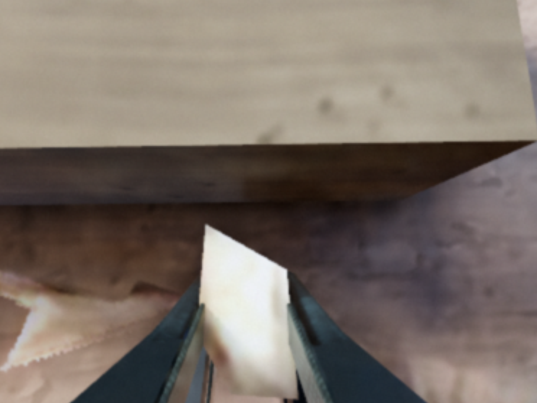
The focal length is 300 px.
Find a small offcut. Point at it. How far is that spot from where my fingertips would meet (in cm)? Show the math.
Where the fingertips would meet: pixel (244, 289), depth ≈ 9.8 cm
Small offcut: pixel (256, 330), depth ≈ 7.3 cm
Forward = object depth - fingertip depth = 7.3 - 9.8 = -2.5 cm
Right of the fingertips ≈ 0.3 cm
Down from the fingertips ≈ 0.4 cm
Distance = √(forward² + right² + down²) = √((-2.5)² + 0.3² + 0.4²) = 2.5 cm
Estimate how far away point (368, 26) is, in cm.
7.0
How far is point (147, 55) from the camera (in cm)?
6.9
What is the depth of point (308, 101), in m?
0.067
